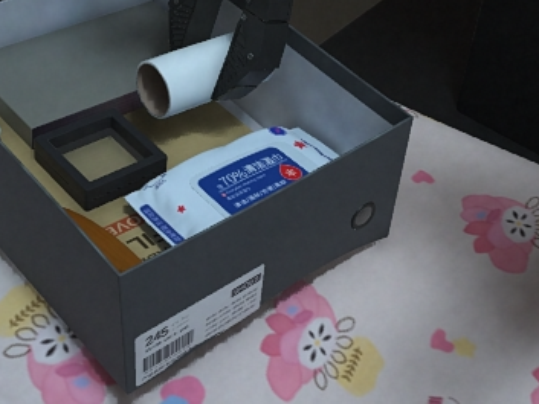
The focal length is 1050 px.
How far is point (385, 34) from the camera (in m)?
1.462
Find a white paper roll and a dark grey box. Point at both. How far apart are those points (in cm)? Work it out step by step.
White paper roll: pixel (185, 81), depth ≈ 74.8 cm
Dark grey box: pixel (316, 217), depth ≈ 69.2 cm
Gap across the image ≈ 12.8 cm
Depth gap = 74.8 - 69.2 = 5.6 cm
Straight-line distance = √(gap across the image² + depth gap²) = √(12.8² + 5.6²) = 14.0 cm
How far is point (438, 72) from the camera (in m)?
1.404
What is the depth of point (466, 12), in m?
1.515
